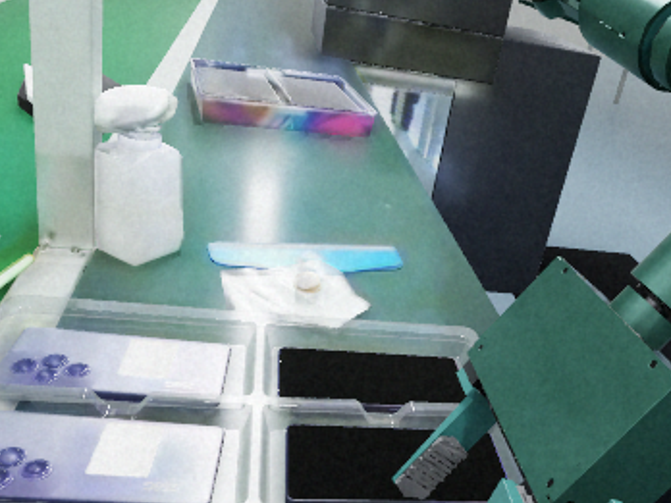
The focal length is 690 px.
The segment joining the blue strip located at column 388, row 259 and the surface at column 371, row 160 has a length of 0.40 m.
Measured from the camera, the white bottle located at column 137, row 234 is 0.73 m away.
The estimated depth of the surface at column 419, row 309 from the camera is 0.74 m.
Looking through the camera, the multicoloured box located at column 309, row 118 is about 1.29 m away.
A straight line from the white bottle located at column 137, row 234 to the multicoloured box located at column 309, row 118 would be 0.62 m long.
